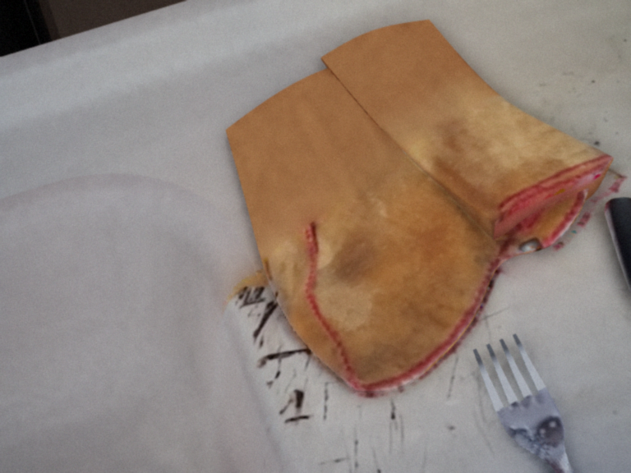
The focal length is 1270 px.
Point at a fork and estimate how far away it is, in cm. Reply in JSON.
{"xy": [529, 416], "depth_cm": 46.4}
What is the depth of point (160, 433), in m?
0.592
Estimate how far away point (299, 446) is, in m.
0.470
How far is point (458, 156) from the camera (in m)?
0.528
